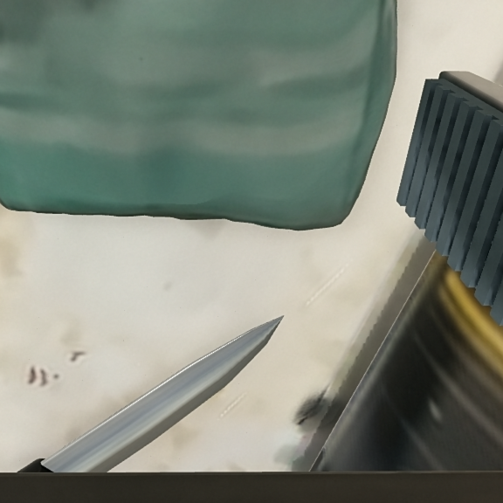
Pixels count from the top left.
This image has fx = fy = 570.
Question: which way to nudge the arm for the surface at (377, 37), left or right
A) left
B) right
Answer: B

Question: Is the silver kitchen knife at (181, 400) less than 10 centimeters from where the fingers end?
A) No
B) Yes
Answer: A

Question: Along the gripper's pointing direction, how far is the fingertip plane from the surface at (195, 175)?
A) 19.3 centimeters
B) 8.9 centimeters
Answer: B

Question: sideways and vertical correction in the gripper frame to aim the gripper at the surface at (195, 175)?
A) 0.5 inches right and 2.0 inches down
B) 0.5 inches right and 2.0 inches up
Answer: A

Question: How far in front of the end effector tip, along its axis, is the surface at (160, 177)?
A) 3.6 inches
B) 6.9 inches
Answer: A

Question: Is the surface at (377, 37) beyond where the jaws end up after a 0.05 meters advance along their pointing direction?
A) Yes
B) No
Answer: A

